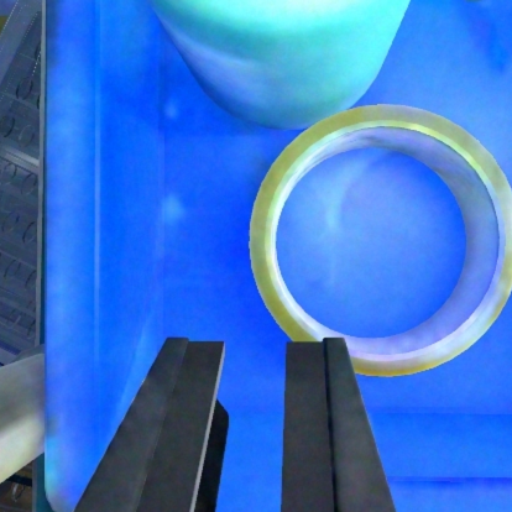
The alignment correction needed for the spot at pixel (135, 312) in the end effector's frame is 4.7 cm left and 2.5 cm down.
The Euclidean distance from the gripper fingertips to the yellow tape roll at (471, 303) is 10.8 cm.
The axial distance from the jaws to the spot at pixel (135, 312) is 8.0 cm.
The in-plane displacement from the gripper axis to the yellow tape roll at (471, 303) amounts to 6.9 cm right and 2.2 cm down.
